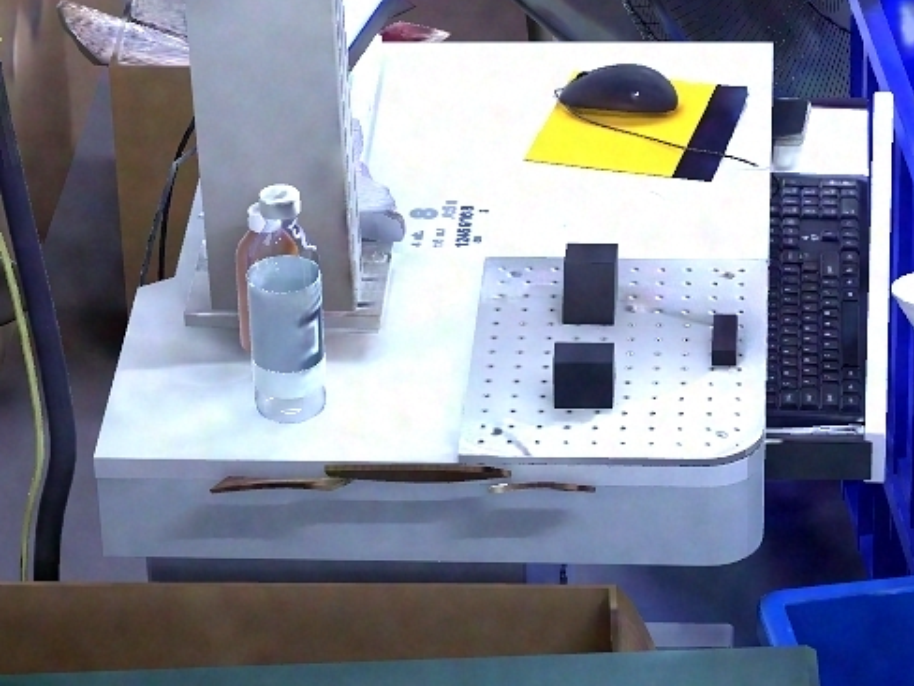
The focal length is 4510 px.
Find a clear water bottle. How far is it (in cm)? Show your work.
Position in the image: (294, 370)
Edges: (249, 322), (321, 318)
Apparent size = √((321 − 249)² + (322 − 318)²) = 72 px
Actual size ≈ 6.3 cm
Depth = focal length × actual size / apparent size = 4510 × 6.3 / 72 = 394.6 cm
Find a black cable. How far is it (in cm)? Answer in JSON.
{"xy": [66, 465], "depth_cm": 398.4}
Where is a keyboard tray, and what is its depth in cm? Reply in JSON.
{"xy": [819, 447], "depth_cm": 400.8}
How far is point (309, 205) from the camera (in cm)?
405.3
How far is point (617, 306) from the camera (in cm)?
411.9
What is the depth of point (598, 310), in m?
4.087
